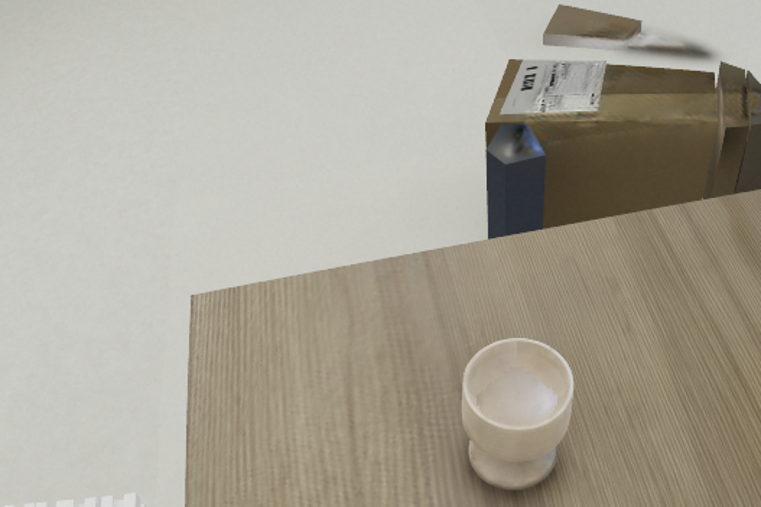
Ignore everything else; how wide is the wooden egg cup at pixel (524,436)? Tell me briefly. About 5 cm.
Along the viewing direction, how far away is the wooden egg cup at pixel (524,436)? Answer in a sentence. The wooden egg cup at pixel (524,436) sits about 30 cm away.
